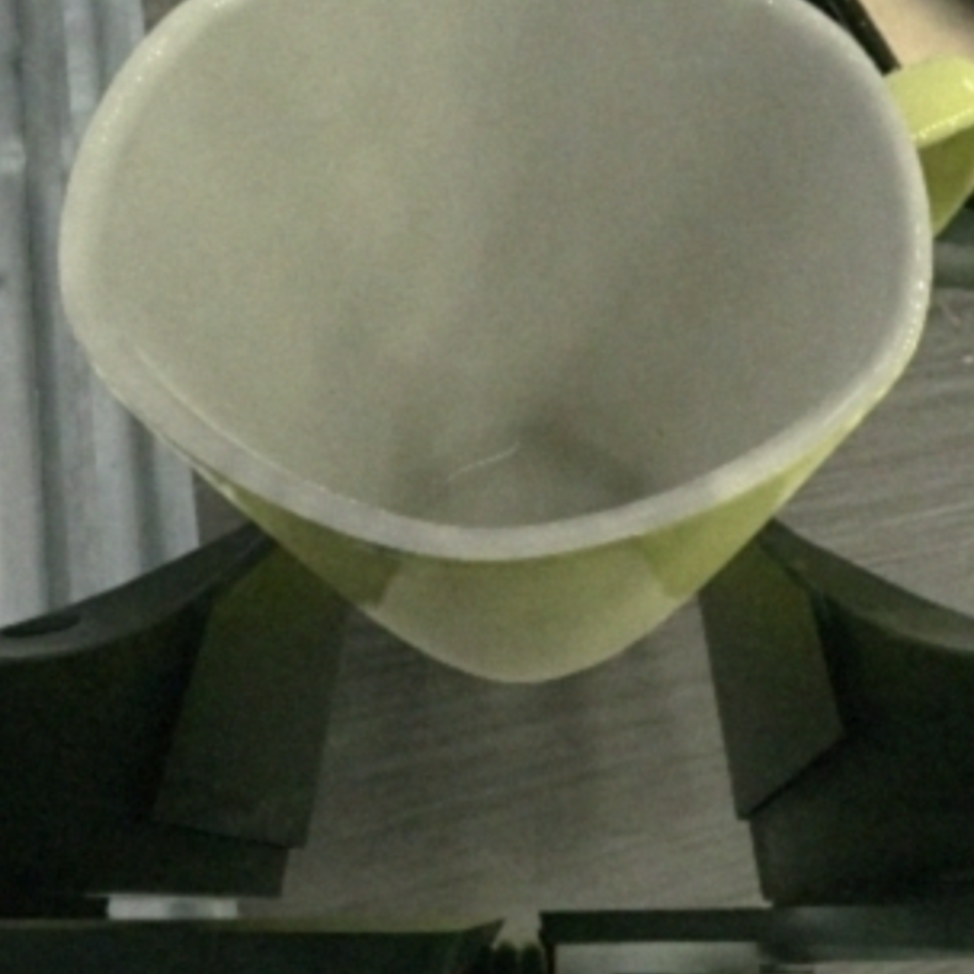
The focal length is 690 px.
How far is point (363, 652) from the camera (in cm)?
18.2
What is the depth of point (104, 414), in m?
0.197
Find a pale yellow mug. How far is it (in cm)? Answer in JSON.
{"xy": [443, 216], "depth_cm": 11.3}
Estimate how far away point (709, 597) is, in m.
0.138
